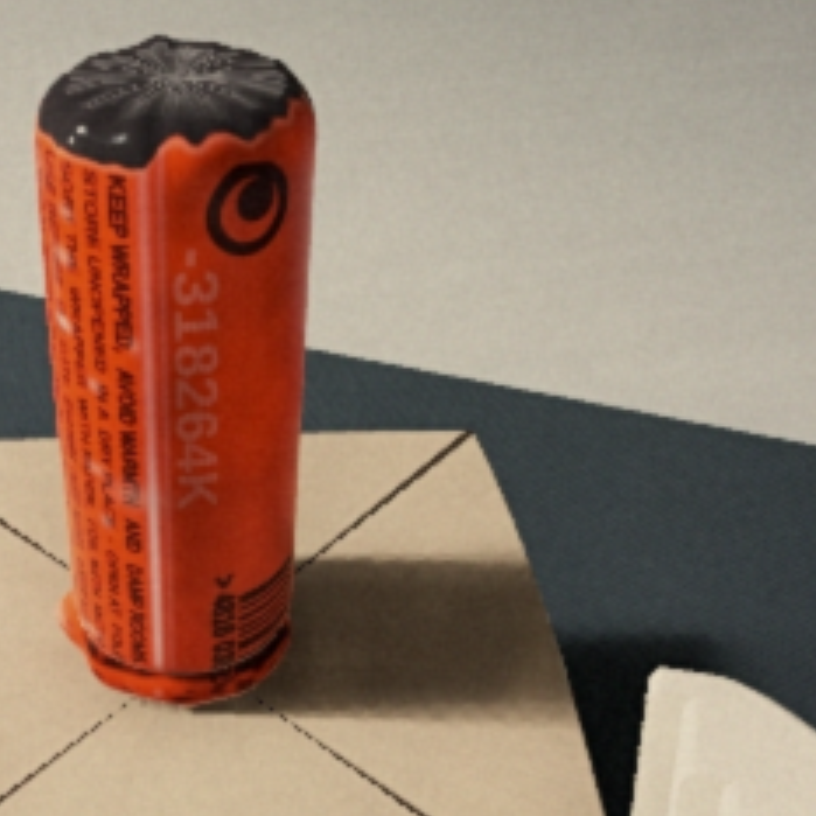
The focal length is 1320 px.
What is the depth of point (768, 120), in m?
0.292
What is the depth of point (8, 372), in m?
0.211
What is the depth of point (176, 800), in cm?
10.7
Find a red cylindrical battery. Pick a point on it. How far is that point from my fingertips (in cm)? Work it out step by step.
Where the fingertips would meet: pixel (218, 687), depth ≈ 8.6 cm
Red cylindrical battery: pixel (180, 229), depth ≈ 8.5 cm
Forward = object depth - fingertip depth = 8.5 - 8.6 = -0.1 cm
Right of the fingertips ≈ -0.2 cm
Down from the fingertips ≈ -2.9 cm
Straight-line distance = √(forward² + right² + down²) = √((-0.1)² + (-0.2)² + (-2.9)²) = 2.9 cm
